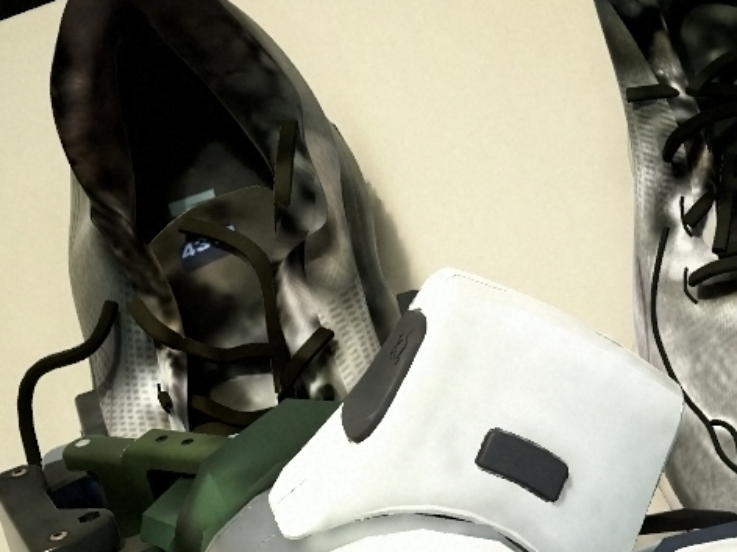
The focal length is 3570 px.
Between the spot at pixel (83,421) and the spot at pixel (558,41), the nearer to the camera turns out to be the spot at pixel (83,421).
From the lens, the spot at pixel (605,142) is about 43.2 inches away.
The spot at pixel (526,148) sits 43.5 inches from the camera.
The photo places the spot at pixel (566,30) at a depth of 44.4 inches.
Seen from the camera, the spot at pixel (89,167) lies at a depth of 40.3 inches.
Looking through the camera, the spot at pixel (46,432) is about 42.8 inches away.
